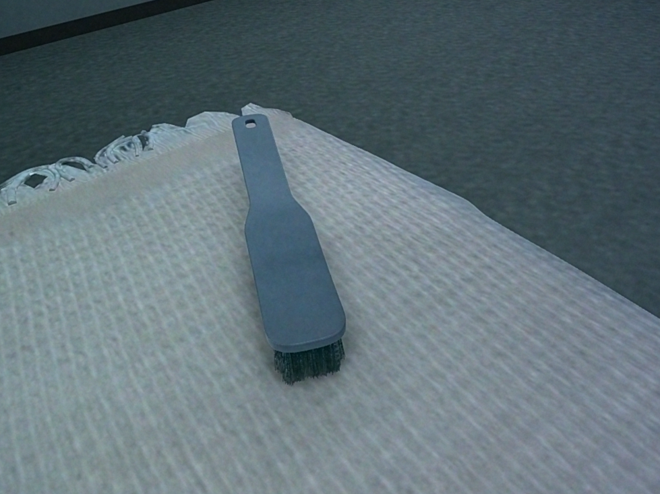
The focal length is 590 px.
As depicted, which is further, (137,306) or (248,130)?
(248,130)

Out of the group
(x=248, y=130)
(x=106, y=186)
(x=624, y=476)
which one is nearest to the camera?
(x=624, y=476)

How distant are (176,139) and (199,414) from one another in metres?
0.29

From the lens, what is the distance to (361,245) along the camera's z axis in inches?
14.14

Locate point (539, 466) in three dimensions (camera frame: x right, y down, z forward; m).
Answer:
(0.083, 0.087, 0.236)

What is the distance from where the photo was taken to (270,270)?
0.30 metres

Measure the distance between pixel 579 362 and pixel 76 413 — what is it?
234mm

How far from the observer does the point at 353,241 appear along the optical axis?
36.3 cm

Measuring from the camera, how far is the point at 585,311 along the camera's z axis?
0.989ft

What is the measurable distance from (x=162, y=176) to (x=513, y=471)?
1.051 ft

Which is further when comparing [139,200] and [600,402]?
[139,200]

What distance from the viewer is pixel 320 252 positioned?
306mm

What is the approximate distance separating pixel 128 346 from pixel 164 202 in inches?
5.41

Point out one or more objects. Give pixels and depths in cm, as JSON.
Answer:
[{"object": "grey brush", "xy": [298, 324], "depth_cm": 26.7}]

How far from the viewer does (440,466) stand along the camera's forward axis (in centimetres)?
23.9

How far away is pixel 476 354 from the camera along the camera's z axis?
0.28m

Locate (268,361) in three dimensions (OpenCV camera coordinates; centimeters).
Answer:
(-3.0, 5.6, 29.0)

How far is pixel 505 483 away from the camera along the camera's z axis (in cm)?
23.1
